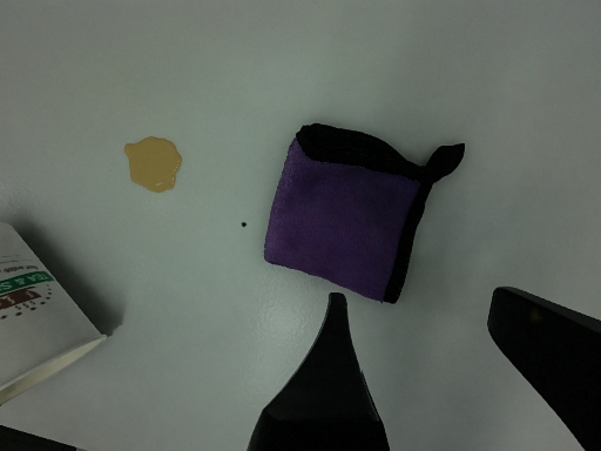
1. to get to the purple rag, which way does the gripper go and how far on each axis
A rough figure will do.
Move the gripper 3 cm left, 2 cm up and 10 cm forward.
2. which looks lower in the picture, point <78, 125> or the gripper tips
The gripper tips are lower in the picture.
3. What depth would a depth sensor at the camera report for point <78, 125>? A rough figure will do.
Roughly 22 cm.
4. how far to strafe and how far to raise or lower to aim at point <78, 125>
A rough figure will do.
Needs 23 cm left and 8 cm up to point at point <78, 125>.
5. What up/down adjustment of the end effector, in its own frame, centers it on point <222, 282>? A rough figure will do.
The up/down offset of point <222, 282> from the tool axis, in the gripper frame, is 5 cm down.
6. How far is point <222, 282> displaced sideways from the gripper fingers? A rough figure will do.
Approximately 12 cm left.
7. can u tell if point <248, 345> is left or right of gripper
Left, as far as I can tell.
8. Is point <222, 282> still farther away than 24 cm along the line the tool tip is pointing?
no
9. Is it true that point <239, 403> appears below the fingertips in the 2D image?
Yes.
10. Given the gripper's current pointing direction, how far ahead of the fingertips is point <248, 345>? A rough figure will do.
9 cm ahead.
